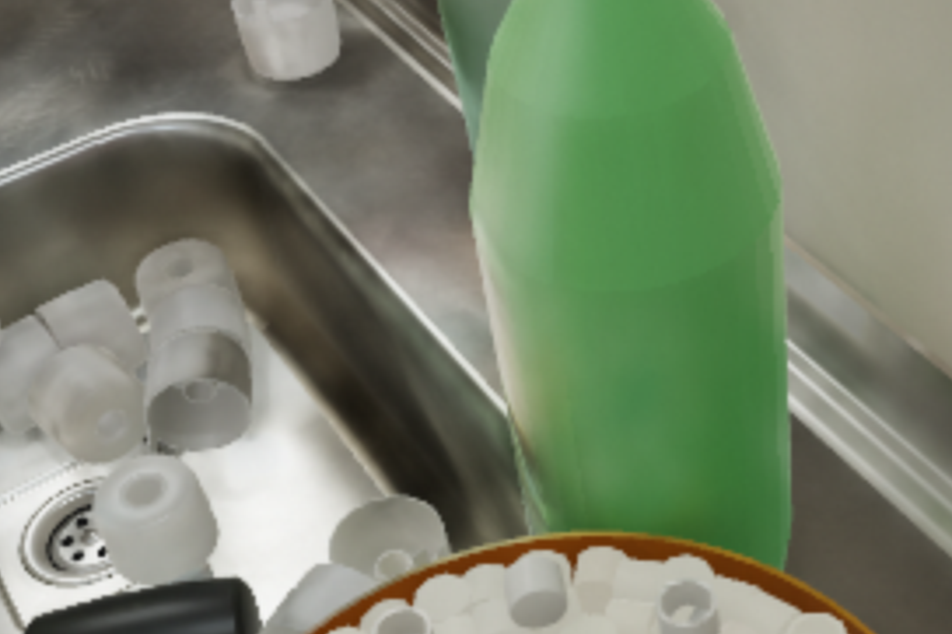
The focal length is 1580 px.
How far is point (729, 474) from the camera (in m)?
0.503
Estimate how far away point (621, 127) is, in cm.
41.6
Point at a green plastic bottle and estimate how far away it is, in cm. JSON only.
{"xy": [649, 92], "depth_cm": 41.5}
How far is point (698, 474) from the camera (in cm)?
49.6
